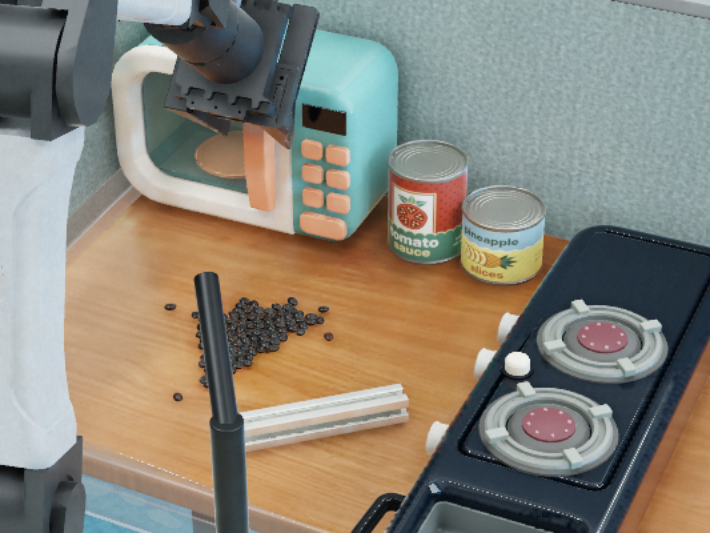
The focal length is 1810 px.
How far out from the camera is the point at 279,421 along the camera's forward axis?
1.306m

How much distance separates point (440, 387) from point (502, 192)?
8.32 inches

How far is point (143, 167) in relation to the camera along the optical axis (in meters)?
1.582

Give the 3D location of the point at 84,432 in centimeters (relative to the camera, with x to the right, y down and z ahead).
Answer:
(-19.8, 12.2, 133.0)

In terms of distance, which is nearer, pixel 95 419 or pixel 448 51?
pixel 95 419

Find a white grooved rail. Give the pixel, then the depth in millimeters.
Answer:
(304,421), 1310 millimeters

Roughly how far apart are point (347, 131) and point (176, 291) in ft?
0.627

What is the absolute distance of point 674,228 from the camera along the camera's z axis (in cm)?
149.8

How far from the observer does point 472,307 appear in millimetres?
1463

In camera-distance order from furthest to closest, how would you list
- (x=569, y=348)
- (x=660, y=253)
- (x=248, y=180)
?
(x=248, y=180), (x=660, y=253), (x=569, y=348)

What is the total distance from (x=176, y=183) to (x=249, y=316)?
0.189 m

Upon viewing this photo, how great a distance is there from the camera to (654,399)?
126.5cm

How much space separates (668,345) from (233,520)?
21.60 inches

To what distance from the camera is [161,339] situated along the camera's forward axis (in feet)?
4.684

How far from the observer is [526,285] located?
58.60 inches

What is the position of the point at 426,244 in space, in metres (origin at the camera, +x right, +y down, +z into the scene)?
(0.060, -0.018, 1.502)

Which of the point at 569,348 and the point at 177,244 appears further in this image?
the point at 177,244

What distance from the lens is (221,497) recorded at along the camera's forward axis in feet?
2.773

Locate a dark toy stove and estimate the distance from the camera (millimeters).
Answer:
(574, 371), 1287 millimeters
